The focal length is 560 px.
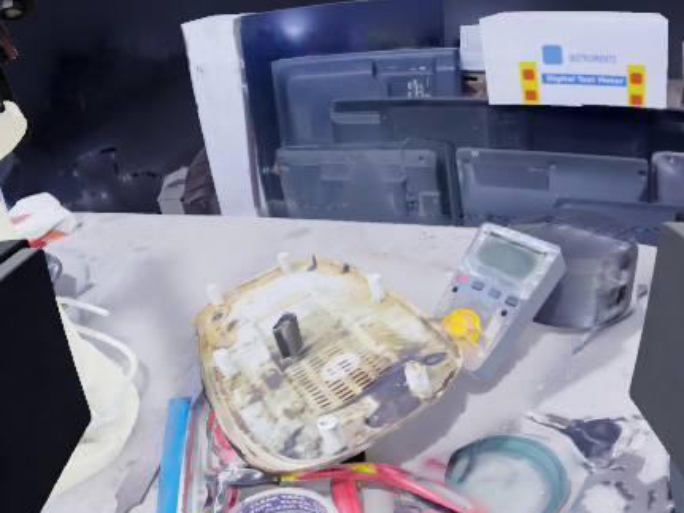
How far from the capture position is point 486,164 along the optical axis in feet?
4.862

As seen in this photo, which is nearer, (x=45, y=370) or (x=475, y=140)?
(x=45, y=370)

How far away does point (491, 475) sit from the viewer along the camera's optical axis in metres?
0.394

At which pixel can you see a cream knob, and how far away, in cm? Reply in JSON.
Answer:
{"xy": [5, 137], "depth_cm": 24.3}

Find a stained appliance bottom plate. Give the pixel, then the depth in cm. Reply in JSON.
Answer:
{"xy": [303, 343], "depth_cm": 52.8}

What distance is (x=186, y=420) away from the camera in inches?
20.27

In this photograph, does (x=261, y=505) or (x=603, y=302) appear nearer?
(x=261, y=505)

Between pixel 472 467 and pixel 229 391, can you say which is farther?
pixel 229 391

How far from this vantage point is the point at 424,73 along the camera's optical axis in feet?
5.713

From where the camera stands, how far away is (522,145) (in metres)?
1.548

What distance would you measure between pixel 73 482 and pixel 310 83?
1.662m

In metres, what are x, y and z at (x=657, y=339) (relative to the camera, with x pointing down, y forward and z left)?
(0.010, 0.063, -0.040)

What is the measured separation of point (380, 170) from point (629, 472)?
1.371 meters

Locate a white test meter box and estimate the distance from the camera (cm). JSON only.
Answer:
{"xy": [575, 43], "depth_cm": 134.5}

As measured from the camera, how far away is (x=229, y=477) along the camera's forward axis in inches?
16.17

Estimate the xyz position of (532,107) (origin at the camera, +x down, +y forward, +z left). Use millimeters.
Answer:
(-425, 1478, -530)

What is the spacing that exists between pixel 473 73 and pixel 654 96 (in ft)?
2.037

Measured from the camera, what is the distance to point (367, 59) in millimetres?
1787

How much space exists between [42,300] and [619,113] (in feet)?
5.179

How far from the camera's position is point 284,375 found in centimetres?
48.0
